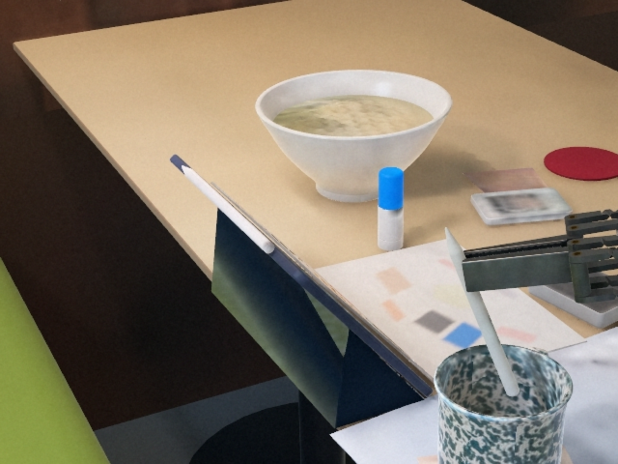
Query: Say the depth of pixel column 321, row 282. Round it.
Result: 87 centimeters
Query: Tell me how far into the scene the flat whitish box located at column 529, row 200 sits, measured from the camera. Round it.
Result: 124 centimeters
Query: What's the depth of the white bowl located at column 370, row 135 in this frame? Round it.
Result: 122 centimeters
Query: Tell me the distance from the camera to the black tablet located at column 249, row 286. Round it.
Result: 102 centimeters
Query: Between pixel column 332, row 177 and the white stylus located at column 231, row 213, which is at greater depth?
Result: pixel column 332, row 177
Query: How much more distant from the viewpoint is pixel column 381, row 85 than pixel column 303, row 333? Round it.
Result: 40 centimeters
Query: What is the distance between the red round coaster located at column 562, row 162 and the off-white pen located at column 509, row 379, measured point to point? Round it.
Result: 59 centimeters
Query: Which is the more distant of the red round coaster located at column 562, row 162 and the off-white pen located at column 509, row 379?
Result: the red round coaster
